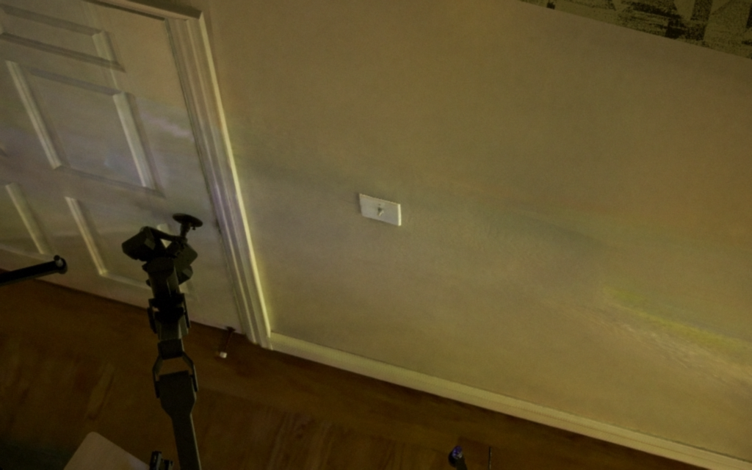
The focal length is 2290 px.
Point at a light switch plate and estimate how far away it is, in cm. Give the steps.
Position in the image: (392, 208)
Edge pixels: (360, 204), (400, 215)
Apparent size = √((400 - 360)² + (215 - 204)²) = 41 px
Actual size ≈ 8.1 cm
Depth = focal length × actual size / apparent size = 2290 × 8.1 / 41 = 452.4 cm
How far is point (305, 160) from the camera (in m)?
4.301
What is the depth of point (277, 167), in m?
4.387
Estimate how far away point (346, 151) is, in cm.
418.9
